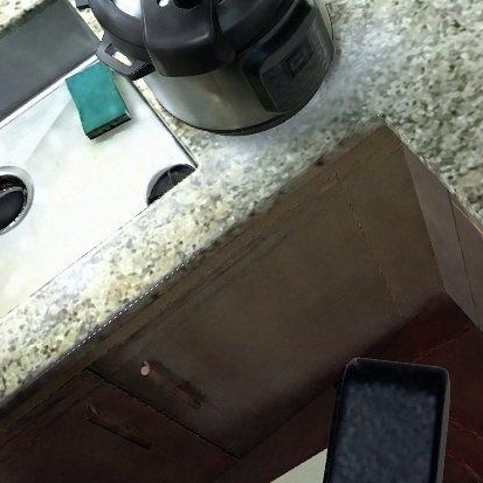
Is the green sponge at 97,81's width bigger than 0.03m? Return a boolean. True
